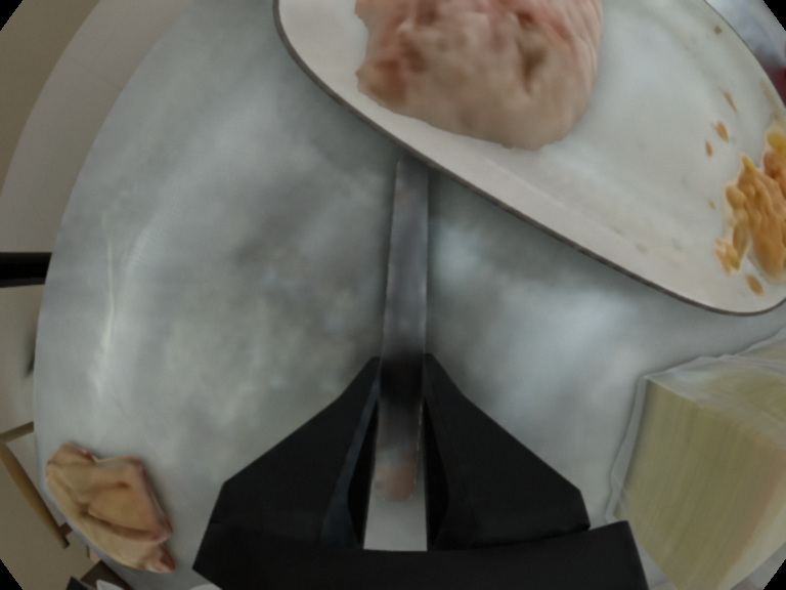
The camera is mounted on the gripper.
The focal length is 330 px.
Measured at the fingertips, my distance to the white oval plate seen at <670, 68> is 20.4 cm.
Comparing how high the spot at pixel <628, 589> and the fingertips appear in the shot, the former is lower.
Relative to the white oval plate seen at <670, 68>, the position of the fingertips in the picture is lower.
